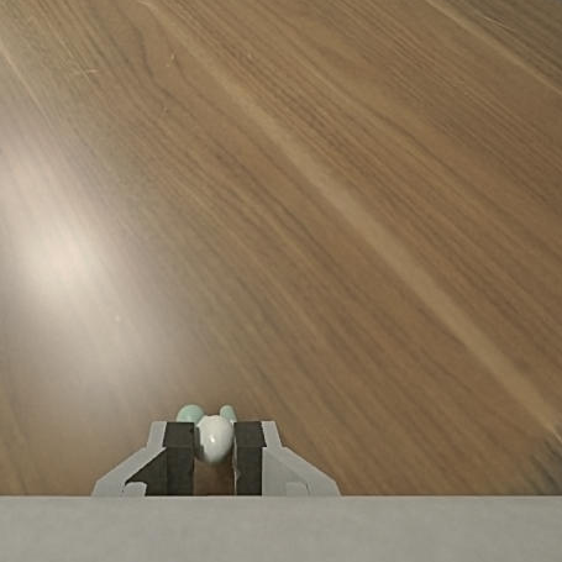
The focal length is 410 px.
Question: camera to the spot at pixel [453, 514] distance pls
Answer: About 0.105 m

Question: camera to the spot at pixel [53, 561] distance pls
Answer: About 0.080 m

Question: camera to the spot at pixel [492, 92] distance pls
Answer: About 0.279 m

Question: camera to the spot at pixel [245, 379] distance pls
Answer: About 0.194 m

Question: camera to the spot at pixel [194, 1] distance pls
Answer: About 0.273 m

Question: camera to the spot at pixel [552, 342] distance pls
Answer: About 0.225 m

